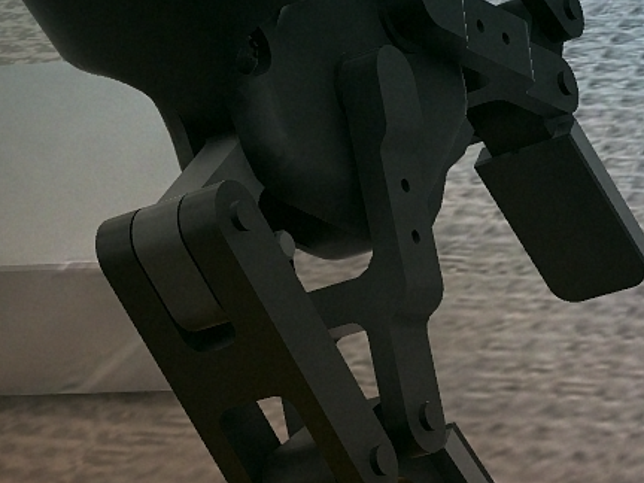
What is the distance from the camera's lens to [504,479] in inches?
22.36

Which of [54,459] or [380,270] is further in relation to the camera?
[54,459]

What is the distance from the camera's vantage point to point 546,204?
52.0 centimetres

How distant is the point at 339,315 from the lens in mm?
439

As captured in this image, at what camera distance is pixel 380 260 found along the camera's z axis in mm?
435

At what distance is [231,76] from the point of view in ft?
1.383

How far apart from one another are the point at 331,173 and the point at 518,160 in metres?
0.091

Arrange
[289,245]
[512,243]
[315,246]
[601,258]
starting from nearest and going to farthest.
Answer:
1. [289,245]
2. [315,246]
3. [601,258]
4. [512,243]

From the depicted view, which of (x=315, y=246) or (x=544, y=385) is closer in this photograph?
(x=315, y=246)

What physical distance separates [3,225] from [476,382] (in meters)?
0.116

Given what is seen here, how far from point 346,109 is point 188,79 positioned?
0.031m

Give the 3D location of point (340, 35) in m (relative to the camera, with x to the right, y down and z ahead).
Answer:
(0.003, -0.035, 0.446)

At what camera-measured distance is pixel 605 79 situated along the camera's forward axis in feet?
2.249

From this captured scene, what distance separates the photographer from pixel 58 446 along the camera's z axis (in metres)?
0.601

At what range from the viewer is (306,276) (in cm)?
63.8

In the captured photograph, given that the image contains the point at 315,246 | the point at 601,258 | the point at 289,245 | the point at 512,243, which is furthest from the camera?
the point at 512,243

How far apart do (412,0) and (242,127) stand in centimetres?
5.0

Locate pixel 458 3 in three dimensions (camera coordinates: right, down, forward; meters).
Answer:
(0.024, -0.043, 0.467)

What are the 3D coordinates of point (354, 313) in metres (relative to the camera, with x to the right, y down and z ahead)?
(0.005, 0.012, 0.437)

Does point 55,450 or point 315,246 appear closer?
point 315,246

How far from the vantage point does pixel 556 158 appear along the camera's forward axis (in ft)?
1.681

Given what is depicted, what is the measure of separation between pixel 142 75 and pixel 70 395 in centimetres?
20.1
